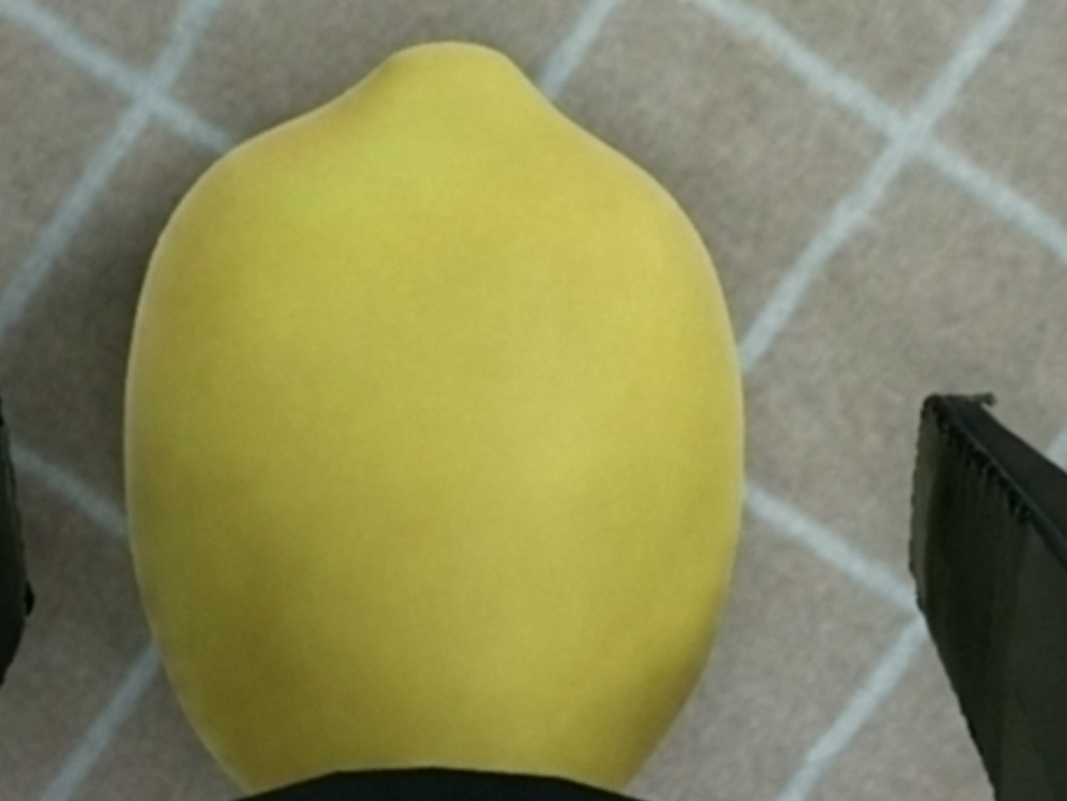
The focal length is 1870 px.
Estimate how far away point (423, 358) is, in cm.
16.8
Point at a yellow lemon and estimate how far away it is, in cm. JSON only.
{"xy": [423, 437], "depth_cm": 16.7}
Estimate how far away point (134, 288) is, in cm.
22.9
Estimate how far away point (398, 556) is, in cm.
16.8
